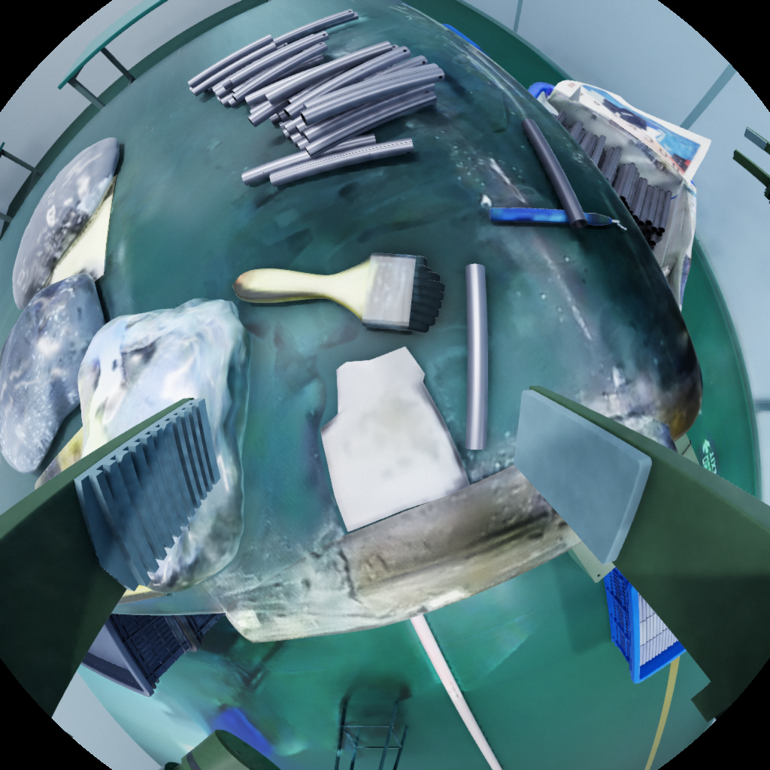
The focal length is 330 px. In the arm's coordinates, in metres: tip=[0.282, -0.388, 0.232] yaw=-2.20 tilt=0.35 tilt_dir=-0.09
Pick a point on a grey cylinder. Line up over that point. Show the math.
Grey cylinder: at (474, 329)
Where the gripper would land: (402, 413)
Offset right in the picture ≈ 0.056 m
Offset up in the picture ≈ 0.059 m
Picture right, in the arm's axes = (cos(yaw), sin(yaw)) = (cos(-2.20), sin(-2.20)) = (-0.589, -0.808)
Picture up, in the arm's axes = (-sin(yaw), cos(yaw)) = (0.808, -0.589)
Move = offset right * picture right + offset up * picture up = 0.056 * (-0.589, -0.808) + 0.059 * (0.808, -0.589) = (0.015, -0.080) m
Target = tip + move = (0.282, -0.388) + (0.015, -0.080) = (0.297, -0.468) m
Length of the move = sqrt(0.015^2 + (-0.080)^2) = 0.081 m
Already lined up (within 0.02 m)? 0.081 >= 0.02, so no
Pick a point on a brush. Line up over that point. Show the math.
Brush: at (413, 284)
Where the gripper would land: (402, 413)
Offset right in the picture ≈ 0.013 m
Offset up in the picture ≈ 0.097 m
Picture right, in the arm's axes = (cos(yaw), sin(yaw)) = (cos(-2.20), sin(-2.20)) = (-0.589, -0.808)
Picture up, in the arm's axes = (-sin(yaw), cos(yaw)) = (0.808, -0.589)
Move = offset right * picture right + offset up * picture up = 0.013 * (-0.589, -0.808) + 0.097 * (0.808, -0.589) = (0.071, -0.068) m
Target = tip + move = (0.282, -0.388) + (0.071, -0.068) = (0.353, -0.456) m
Length of the move = sqrt(0.071^2 + (-0.068)^2) = 0.098 m
Already lined up (within 0.02 m)? 0.098 >= 0.02, so no
